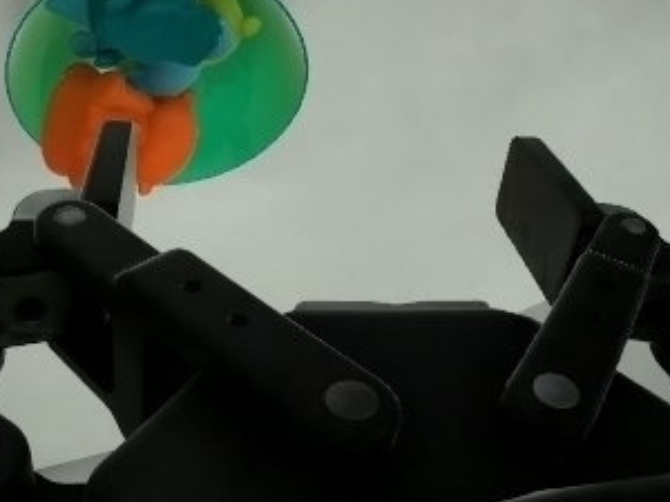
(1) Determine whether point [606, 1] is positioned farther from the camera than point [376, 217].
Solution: nope
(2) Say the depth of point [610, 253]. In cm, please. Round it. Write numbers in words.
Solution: twelve centimetres
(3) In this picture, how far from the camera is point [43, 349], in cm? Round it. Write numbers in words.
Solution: seventy centimetres
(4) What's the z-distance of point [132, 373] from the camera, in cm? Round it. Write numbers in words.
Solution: ten centimetres
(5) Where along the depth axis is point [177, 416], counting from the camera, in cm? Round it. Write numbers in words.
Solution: eight centimetres
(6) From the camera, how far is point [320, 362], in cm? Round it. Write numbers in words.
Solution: nine centimetres
